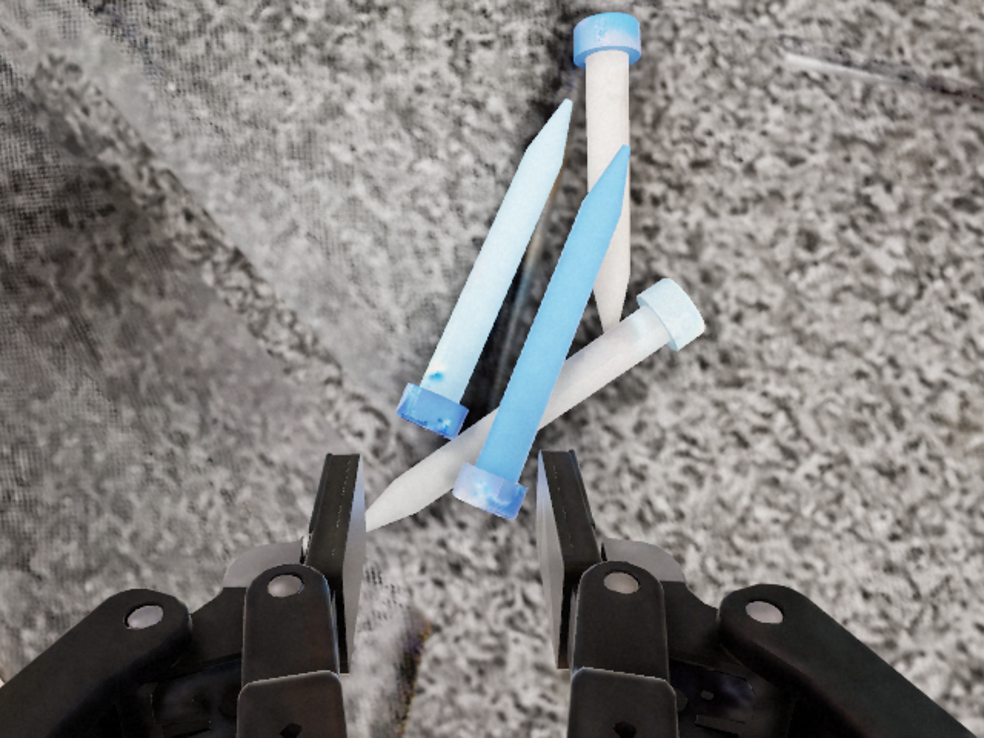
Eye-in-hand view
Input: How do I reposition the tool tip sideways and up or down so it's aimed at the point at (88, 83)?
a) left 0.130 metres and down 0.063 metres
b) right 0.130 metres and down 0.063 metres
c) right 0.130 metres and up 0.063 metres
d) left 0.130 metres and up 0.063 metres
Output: d) left 0.130 metres and up 0.063 metres
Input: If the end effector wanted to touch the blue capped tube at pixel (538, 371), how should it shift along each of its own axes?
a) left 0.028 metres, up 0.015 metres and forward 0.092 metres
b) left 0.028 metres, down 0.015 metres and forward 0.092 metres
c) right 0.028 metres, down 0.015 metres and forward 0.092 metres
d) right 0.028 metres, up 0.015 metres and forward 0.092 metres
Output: c) right 0.028 metres, down 0.015 metres and forward 0.092 metres
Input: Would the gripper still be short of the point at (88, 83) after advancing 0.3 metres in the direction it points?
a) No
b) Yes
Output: a) No
